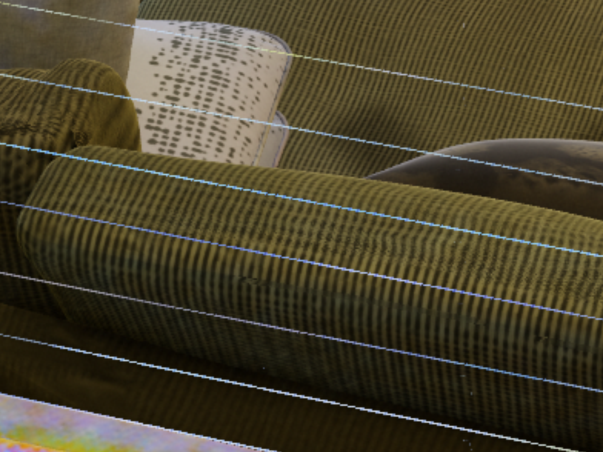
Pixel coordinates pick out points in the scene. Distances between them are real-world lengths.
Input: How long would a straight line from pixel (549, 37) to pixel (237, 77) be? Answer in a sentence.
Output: Pixel (549, 37) and pixel (237, 77) are 0.33 metres apart.
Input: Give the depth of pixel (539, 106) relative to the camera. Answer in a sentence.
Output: From where the picture was taken, pixel (539, 106) is about 3.16 metres away.
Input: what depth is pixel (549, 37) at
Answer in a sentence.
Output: The distance from the camera to pixel (549, 37) is 3.22 metres.
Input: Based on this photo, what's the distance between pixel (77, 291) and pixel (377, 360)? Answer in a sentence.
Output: The Euclidean distance from pixel (77, 291) to pixel (377, 360) measures 0.20 metres.
